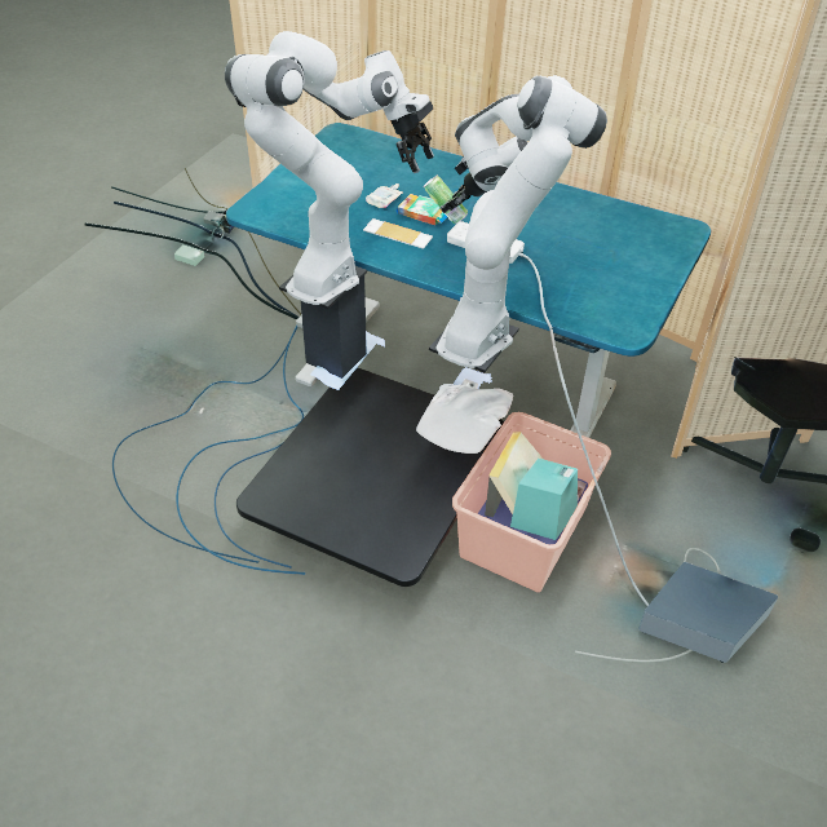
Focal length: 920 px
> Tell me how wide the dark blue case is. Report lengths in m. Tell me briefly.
Around 0.29 m across.
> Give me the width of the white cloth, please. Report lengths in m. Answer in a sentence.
I'd estimate 0.22 m.
